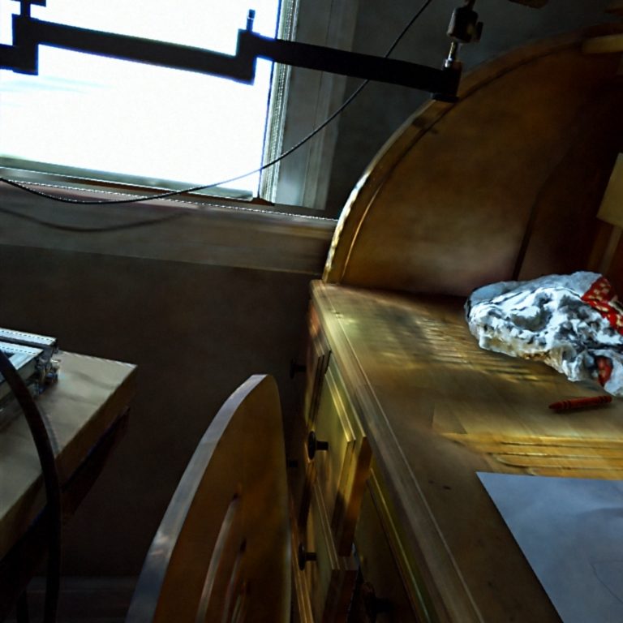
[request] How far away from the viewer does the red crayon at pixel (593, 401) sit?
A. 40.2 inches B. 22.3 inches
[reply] B
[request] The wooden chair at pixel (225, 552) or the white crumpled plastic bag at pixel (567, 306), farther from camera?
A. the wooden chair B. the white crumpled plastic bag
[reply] B
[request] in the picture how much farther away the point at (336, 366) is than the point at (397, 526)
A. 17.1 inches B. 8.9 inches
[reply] B
